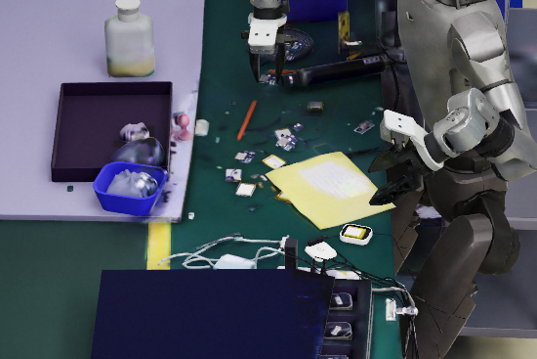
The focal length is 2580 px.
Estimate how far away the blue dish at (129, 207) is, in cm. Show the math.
Actual size ≈ 11.6 cm
Opposite edges: (92, 183), (160, 193)
Size in the image = √((160 − 92)² + (193 − 183)²) = 69 px
Distance = focal length × actual size / size in the image = 2580 × 11.6 / 69 = 433.7 cm
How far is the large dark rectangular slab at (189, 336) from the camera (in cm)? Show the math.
Actual size ≈ 34.4 cm
Opposite edges: (93, 336), (323, 336)
Size in the image = 323 − 93 = 230 px
Distance = focal length × actual size / size in the image = 2580 × 34.4 / 230 = 385.9 cm
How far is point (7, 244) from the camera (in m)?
4.19
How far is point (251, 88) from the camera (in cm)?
458.3
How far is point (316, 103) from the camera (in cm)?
451.9
